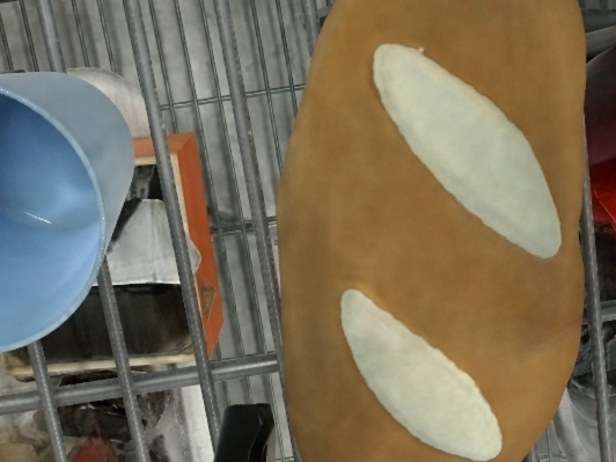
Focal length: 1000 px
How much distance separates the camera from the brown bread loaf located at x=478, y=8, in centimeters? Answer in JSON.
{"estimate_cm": 18}
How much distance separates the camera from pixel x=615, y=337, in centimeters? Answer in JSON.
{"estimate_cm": 75}
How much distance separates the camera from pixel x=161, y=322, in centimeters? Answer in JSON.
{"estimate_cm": 62}
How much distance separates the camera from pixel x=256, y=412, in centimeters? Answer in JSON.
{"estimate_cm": 15}
